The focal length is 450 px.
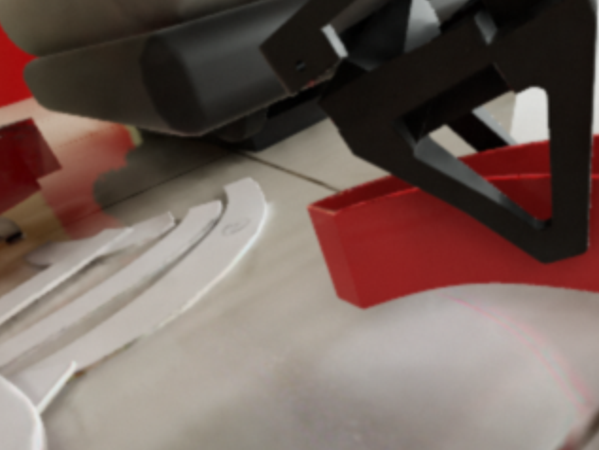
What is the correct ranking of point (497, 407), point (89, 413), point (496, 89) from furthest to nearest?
point (89, 413) > point (497, 407) > point (496, 89)

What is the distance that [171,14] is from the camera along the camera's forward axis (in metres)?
0.317

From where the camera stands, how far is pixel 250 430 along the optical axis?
0.156 m

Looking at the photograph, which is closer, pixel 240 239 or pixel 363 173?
pixel 240 239

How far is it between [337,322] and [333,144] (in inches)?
9.28

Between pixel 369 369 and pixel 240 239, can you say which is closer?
pixel 369 369

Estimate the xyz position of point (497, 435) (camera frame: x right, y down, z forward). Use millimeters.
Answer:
(59, 62, 124)

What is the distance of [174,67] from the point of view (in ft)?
1.002

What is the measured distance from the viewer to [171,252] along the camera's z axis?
0.961 ft

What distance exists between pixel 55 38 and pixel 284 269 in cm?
38.4

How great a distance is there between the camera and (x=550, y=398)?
0.128m

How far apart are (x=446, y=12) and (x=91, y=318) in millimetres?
406

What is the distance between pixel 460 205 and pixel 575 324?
66 millimetres

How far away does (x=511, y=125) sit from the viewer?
1.059ft

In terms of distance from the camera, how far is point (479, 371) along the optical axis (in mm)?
145

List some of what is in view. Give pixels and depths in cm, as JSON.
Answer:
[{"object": "white crescent template", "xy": [169, 290], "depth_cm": 25.2}]

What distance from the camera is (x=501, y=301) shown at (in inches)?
6.72

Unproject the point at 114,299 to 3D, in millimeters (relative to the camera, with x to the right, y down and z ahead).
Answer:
(-102, 42, 264)
